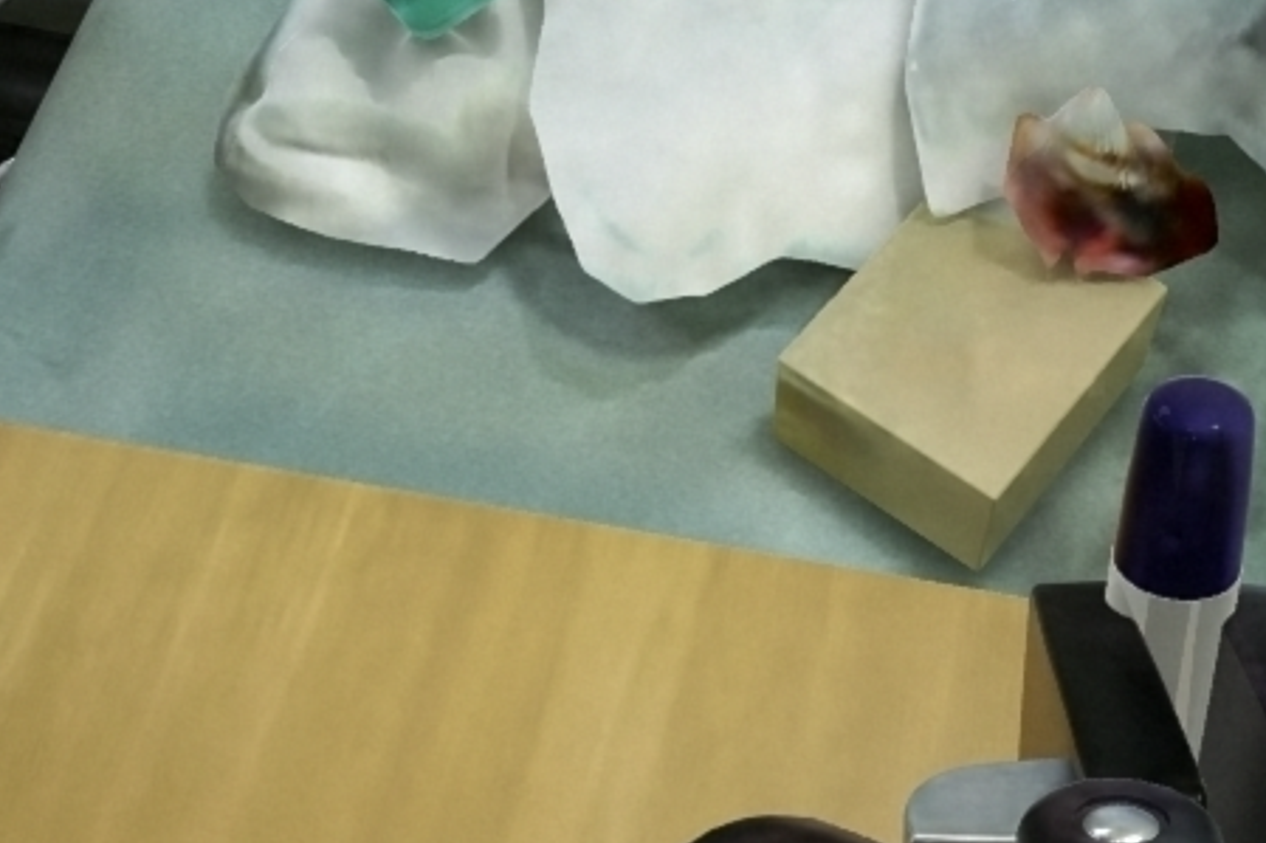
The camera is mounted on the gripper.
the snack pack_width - 0.061 metres
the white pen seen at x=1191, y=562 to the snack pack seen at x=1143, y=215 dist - 0.632 metres
